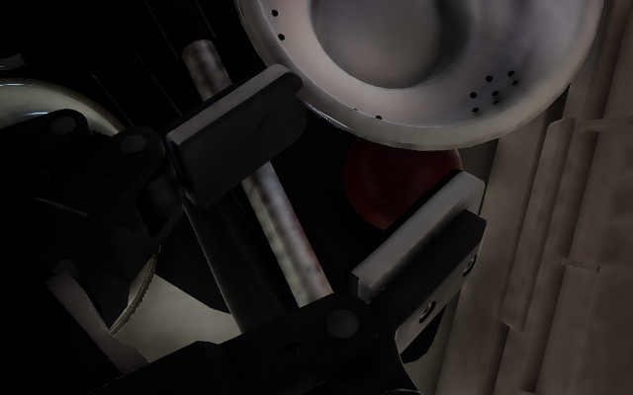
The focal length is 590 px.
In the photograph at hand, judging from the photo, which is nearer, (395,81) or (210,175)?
(210,175)

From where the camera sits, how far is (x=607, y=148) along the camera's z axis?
0.498ft

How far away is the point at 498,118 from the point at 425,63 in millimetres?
57

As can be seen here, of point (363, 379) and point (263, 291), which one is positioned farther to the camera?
point (263, 291)

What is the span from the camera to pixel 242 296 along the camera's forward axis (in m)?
0.177

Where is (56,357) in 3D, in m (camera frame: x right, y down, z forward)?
(-0.042, 0.026, 0.095)

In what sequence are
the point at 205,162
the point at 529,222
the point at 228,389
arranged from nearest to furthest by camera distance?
the point at 228,389
the point at 205,162
the point at 529,222

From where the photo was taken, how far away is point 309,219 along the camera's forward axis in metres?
0.213

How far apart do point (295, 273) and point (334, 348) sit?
0.074 meters

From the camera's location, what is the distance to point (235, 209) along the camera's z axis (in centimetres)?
18.3

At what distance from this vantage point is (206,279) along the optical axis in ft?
0.698

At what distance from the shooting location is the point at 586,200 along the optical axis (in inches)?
6.17

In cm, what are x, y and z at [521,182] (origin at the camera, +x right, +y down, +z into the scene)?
(6.3, -0.5, 18.3)

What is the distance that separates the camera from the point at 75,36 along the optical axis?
19.4 centimetres

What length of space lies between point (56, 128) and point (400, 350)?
8.6 centimetres

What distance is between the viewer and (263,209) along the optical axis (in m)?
0.173

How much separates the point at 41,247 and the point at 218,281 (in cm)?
8.3
